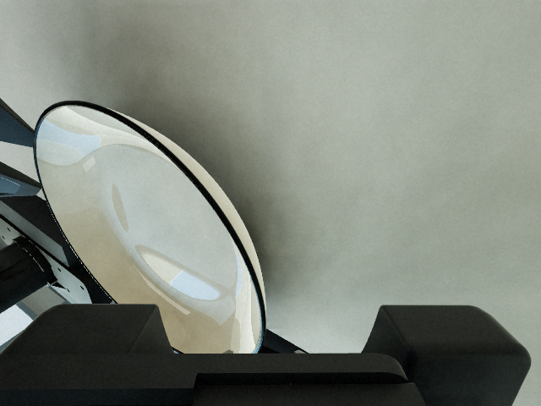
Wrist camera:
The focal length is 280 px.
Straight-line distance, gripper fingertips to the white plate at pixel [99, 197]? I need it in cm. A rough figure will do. 16 cm
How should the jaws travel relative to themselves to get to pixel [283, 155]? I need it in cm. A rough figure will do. 1 cm to the right; 10 cm up; 1 cm forward
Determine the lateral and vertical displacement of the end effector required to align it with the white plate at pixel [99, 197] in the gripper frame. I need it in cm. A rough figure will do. 12 cm to the left; 6 cm up
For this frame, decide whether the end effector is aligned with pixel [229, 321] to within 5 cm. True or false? true
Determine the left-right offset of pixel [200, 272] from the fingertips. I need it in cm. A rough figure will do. 4 cm to the left
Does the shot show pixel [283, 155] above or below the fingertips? above
